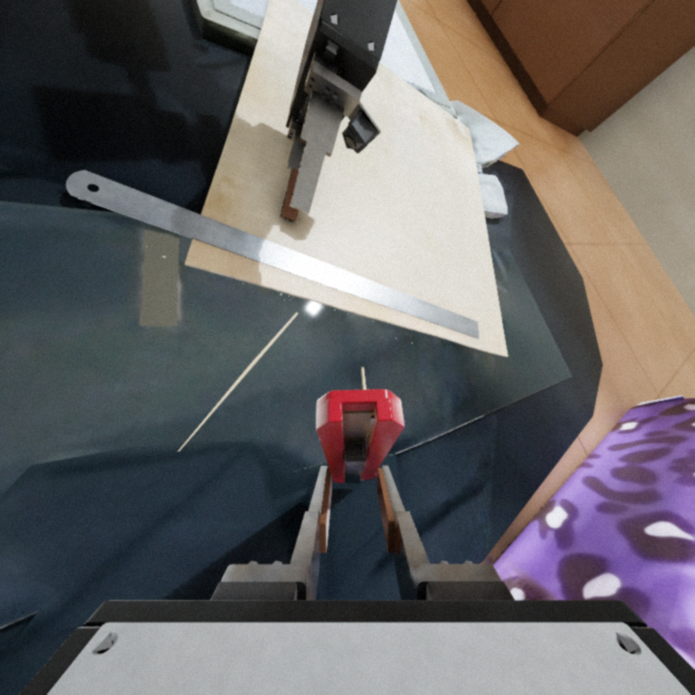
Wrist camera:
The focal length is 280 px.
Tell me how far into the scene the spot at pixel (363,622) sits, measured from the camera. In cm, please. 7.0 cm.
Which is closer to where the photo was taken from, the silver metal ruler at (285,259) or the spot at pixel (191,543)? The spot at pixel (191,543).
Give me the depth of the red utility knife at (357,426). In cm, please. 10.4 cm.
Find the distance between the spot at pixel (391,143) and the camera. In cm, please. 42.6 cm.
